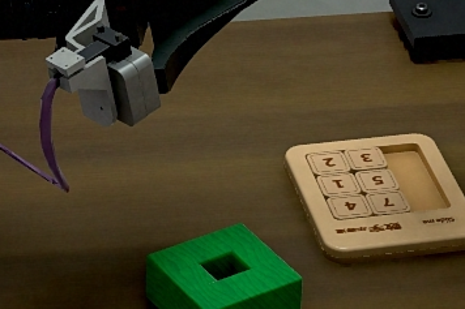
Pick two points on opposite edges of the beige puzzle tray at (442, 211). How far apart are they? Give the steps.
Real size ≈ 11.6 cm
Edges: (300, 207), (459, 188)
Size in the image = √((459 - 300)² + (207 - 188)²) = 160 px
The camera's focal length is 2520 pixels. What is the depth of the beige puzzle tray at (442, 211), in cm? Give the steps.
Distance = focal length · real size / size in the image = 2520 · 11.6 / 160 = 182.7 cm
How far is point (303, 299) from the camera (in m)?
1.695
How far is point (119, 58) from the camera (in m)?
1.500
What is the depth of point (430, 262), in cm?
174.2
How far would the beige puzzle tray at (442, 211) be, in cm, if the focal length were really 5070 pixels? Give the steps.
Distance = focal length · real size / size in the image = 5070 · 11.6 / 160 = 367.6 cm
